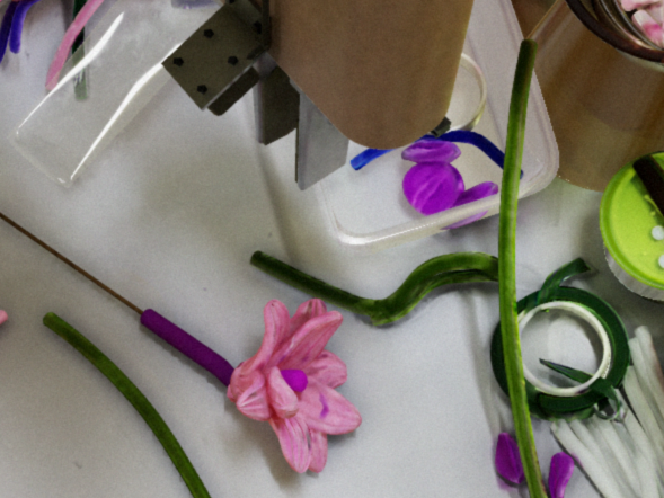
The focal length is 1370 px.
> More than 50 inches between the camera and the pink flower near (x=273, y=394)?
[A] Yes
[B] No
B
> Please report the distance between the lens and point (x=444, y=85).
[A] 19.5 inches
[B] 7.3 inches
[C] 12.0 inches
A
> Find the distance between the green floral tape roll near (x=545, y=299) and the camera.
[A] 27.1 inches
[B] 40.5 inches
A
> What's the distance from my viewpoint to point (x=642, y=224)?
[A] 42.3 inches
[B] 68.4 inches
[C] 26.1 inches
C
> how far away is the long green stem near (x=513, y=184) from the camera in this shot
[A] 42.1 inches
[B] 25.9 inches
B
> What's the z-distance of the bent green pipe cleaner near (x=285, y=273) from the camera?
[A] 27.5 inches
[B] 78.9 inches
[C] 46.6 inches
A
